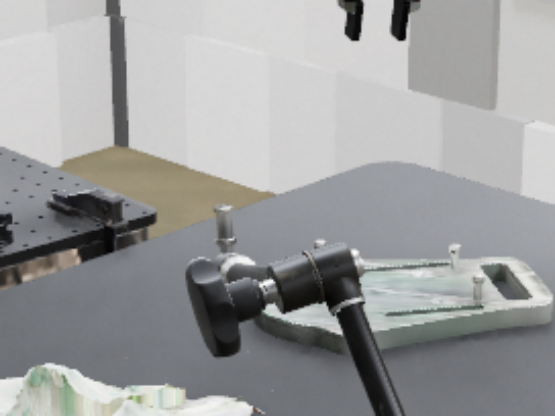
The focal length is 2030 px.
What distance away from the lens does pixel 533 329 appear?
1.893 m

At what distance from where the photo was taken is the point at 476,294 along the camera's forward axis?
190.4cm

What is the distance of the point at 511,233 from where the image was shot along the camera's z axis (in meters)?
2.132

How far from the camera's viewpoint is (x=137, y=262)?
6.757ft

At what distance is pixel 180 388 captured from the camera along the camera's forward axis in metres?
1.775

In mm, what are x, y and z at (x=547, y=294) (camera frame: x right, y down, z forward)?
(257, 82, 1920)

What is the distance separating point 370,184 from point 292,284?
885 mm

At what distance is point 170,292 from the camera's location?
198.3 centimetres

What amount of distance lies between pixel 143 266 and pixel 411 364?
351 millimetres

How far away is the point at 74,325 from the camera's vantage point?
1.908 meters

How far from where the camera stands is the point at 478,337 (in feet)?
6.155

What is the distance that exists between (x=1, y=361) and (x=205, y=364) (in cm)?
18.3

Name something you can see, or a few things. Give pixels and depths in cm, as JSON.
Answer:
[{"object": "marbled plate", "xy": [415, 310], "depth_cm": 188.7}]

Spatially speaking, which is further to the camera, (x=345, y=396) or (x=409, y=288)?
(x=409, y=288)

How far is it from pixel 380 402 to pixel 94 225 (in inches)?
30.47

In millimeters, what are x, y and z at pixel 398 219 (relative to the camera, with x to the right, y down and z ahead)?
(130, 12, 2174)
